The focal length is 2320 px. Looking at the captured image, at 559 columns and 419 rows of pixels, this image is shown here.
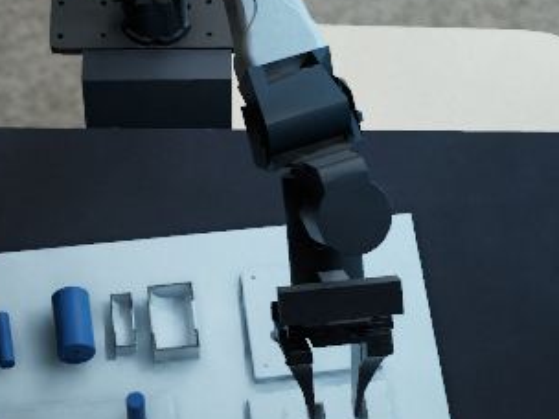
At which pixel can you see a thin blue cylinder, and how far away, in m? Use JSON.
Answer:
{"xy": [2, 335], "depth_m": 1.985}

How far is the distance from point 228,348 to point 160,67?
31.9cm

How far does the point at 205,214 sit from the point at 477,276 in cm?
25.0

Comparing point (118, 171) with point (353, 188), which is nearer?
point (353, 188)

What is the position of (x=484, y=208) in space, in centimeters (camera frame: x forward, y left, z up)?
(209.1, -18.5, 0.1)

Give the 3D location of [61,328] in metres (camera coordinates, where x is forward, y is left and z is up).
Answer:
(1.973, 0.184, -0.100)

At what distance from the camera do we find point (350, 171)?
168.7 cm

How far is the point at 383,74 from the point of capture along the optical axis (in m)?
2.884

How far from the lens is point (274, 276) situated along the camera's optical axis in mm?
2029

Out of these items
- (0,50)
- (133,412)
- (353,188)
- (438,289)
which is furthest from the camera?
(0,50)

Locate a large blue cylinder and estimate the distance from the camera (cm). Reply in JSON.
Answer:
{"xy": [74, 322], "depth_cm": 197.2}

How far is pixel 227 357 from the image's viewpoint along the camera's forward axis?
6.535ft

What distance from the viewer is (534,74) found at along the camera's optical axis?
9.473 feet

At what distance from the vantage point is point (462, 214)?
2087 millimetres

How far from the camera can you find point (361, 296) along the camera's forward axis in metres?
1.695

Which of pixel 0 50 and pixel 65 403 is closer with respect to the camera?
pixel 65 403

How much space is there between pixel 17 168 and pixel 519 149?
0.458 metres

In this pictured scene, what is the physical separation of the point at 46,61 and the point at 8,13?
0.341 feet

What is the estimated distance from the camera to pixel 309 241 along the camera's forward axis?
1.759 metres
